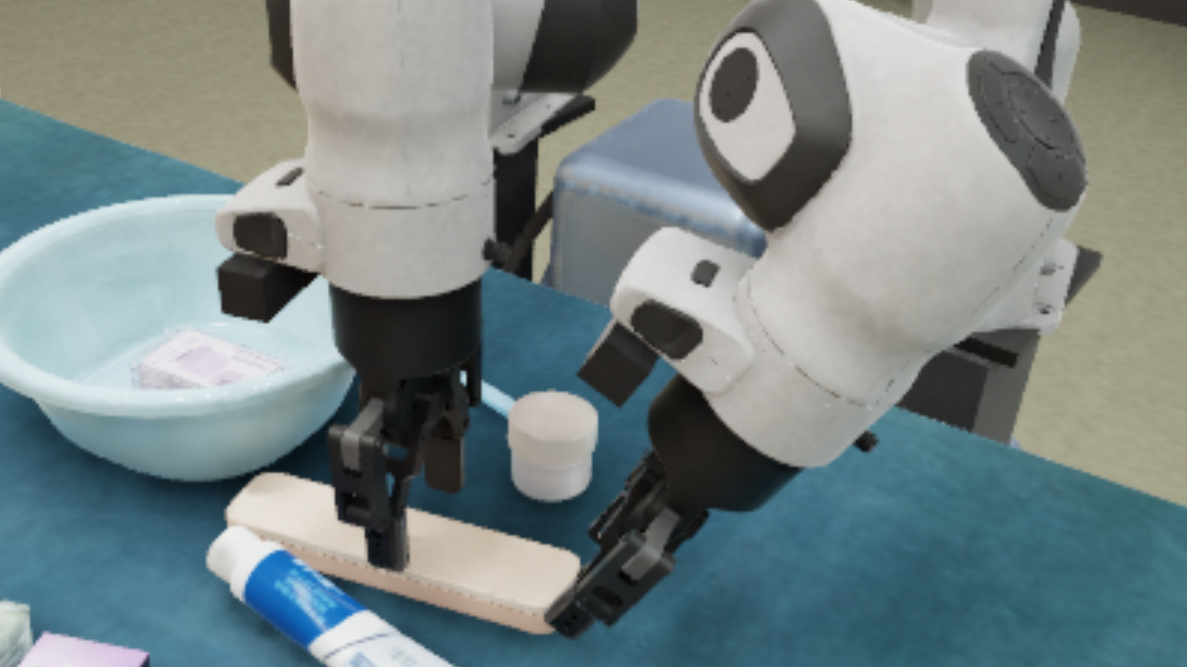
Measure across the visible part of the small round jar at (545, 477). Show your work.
Real span ≈ 4.7 cm
Edges: (511, 476), (588, 479)
Apparent span = √((588 − 511)² + (479 − 476)²) = 77 px
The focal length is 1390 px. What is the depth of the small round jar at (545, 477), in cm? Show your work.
Depth = focal length × real span ÷ apparent span = 1390 × 4.7 ÷ 77 = 84.8 cm
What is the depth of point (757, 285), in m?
0.60
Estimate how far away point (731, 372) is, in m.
0.60
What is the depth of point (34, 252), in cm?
89.4
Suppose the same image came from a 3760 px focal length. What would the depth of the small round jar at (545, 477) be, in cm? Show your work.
Depth = focal length × real span ÷ apparent span = 3760 × 4.7 ÷ 77 = 229.5 cm
